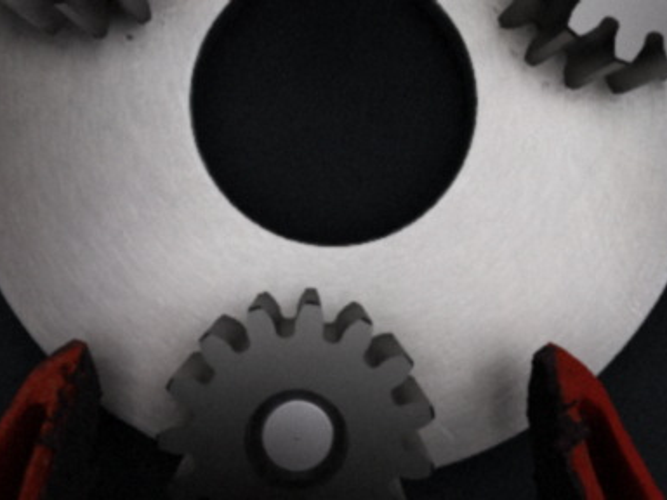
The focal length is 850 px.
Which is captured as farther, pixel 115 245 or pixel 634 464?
pixel 115 245

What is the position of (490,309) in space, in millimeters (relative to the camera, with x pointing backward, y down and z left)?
(-154, 11, -28)

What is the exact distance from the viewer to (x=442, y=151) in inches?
6.33

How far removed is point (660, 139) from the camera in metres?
0.154

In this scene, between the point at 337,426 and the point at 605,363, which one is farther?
the point at 605,363

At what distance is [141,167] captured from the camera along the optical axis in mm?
151

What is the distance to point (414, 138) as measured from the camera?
16.1 cm

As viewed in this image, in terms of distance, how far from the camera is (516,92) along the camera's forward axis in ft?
0.501

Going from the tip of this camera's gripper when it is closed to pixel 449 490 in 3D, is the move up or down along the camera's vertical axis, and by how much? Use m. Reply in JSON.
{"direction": "down", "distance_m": 0.024}

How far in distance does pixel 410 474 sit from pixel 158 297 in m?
0.055

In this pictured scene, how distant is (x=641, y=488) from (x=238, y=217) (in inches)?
3.14

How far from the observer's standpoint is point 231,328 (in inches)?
5.54

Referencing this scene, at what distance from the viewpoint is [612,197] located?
0.505 ft

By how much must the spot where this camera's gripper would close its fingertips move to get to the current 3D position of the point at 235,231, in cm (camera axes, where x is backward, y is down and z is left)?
(-2.1, -2.6, 1.5)

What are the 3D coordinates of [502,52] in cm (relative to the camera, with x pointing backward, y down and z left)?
(-15.2, -3.5, -3.0)

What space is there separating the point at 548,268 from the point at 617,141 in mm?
26

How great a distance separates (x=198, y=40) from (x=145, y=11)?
0.036ft

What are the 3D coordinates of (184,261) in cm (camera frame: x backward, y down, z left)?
(-15.2, 0.2, 2.7)

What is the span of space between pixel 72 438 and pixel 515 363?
7.9cm

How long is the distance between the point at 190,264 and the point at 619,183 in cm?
7.8

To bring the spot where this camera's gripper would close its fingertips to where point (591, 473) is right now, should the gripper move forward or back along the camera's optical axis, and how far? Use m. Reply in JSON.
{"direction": "back", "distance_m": 0.022}

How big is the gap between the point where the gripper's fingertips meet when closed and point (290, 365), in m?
0.007

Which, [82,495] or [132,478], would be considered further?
[132,478]

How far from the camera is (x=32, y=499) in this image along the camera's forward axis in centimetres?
10.5

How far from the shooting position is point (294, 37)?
0.159 metres
